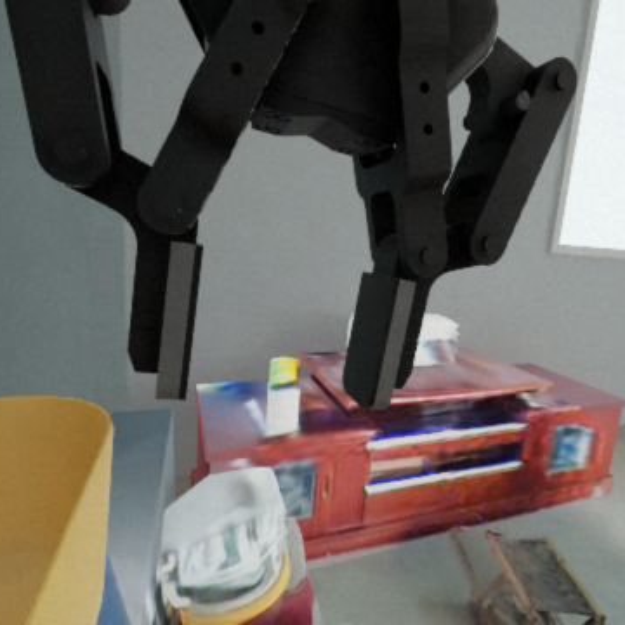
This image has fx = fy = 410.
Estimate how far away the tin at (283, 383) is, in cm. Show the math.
Physical size ≈ 20.4 cm
Endpoints: (281, 430), (285, 357)
Size in the image = √((285 − 281)² + (430 − 357)²) = 73 px
Distance from the camera = focal length × physical size / size in the image = 410 × 20.4 / 73 = 114.6 cm
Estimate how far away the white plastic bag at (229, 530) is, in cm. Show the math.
Physical size ≈ 23.1 cm
Endpoints: (161, 551), (284, 514)
Size in the image = √((284 − 161)² + (551 − 514)²) = 128 px
Distance from the camera = focal length × physical size / size in the image = 410 × 23.1 / 128 = 74.0 cm
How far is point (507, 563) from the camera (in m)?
1.010
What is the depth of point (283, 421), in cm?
114.6
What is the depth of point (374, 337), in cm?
11.3
